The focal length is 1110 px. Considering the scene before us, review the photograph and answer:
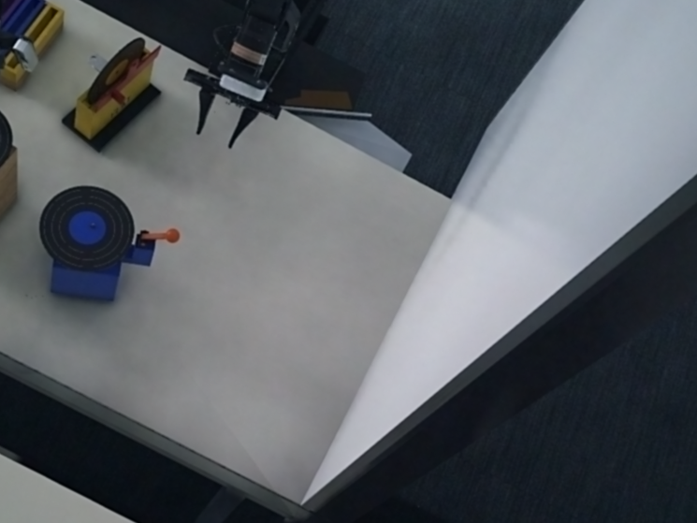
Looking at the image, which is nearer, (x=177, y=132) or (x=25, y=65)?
(x=25, y=65)

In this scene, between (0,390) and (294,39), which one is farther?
(0,390)

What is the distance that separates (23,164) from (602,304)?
1.210 metres

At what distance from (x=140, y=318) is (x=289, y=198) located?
373 mm

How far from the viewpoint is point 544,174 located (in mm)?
1376

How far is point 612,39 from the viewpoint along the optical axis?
4.751 feet

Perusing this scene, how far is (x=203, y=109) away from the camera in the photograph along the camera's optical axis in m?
1.788

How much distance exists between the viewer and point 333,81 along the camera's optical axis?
2.228 metres

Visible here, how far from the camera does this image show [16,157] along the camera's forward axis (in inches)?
71.23

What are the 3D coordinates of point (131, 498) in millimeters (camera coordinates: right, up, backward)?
(-498, -543, -2540)

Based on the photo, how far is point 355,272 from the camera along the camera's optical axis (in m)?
2.072

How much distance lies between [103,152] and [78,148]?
4.6 centimetres

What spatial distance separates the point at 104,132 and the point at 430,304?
0.728 m

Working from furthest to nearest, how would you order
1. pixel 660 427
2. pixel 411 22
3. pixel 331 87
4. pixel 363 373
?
pixel 411 22 → pixel 660 427 → pixel 331 87 → pixel 363 373

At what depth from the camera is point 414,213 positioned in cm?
215.6

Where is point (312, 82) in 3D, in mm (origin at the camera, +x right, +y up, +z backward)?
(-73, 356, -2213)

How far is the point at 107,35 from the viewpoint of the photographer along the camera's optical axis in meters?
2.129

